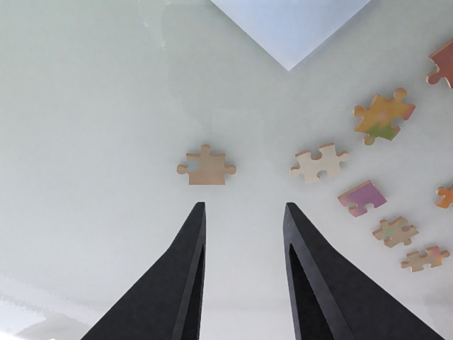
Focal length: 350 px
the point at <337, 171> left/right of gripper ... Right
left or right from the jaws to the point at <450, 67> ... Right
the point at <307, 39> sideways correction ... 21 mm to the right
